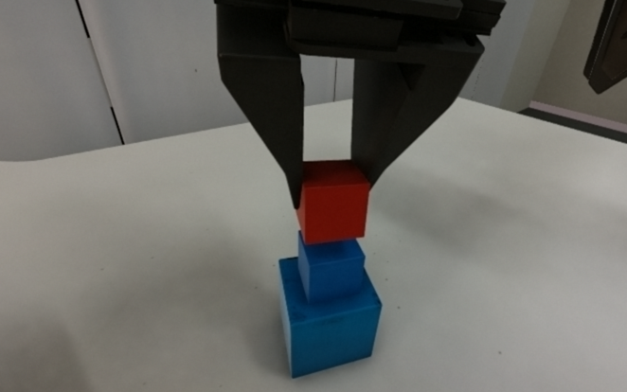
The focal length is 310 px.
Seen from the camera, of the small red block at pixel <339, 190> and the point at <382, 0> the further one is the small red block at pixel <339, 190>.
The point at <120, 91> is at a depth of 18.2 inches.
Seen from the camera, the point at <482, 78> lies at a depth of 46.6 inches.
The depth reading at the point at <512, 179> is 16.1 inches.
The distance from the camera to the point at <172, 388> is 7.3 inches.
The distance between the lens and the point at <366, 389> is 6.9 inches.
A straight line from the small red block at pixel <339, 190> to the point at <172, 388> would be 5.8 inches long.
